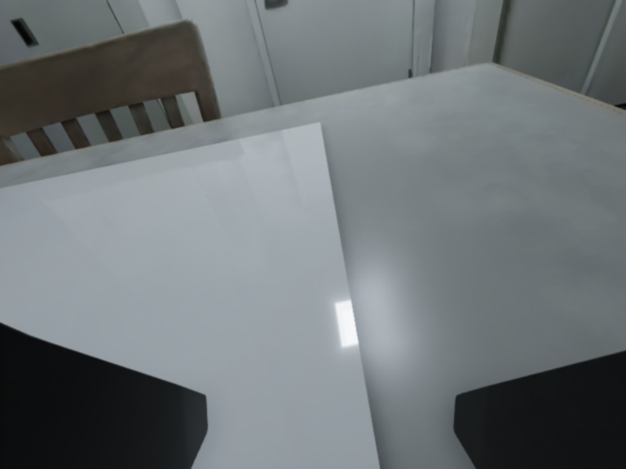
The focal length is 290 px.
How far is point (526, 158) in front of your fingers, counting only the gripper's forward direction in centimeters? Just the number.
14.9
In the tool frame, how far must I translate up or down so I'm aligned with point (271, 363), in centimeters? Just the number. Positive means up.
-1.2
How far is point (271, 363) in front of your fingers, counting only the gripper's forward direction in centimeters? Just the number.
4.3
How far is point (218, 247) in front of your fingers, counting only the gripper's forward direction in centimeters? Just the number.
12.0
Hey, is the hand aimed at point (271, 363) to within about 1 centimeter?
No
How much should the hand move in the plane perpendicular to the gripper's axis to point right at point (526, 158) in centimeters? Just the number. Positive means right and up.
15.8, 9.1
